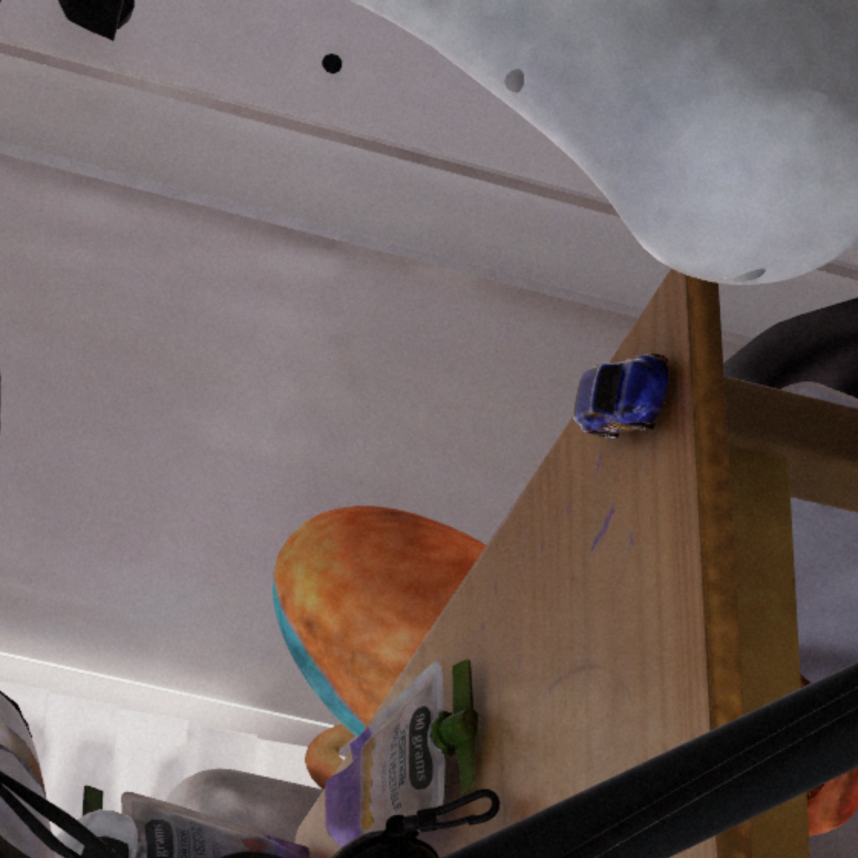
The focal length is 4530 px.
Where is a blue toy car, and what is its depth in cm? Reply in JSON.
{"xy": [621, 399], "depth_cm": 199.5}
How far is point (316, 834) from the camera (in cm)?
235.3
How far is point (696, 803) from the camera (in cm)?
115.1
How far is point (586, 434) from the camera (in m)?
2.085
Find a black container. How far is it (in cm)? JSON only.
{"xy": [400, 849], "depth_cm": 209.2}
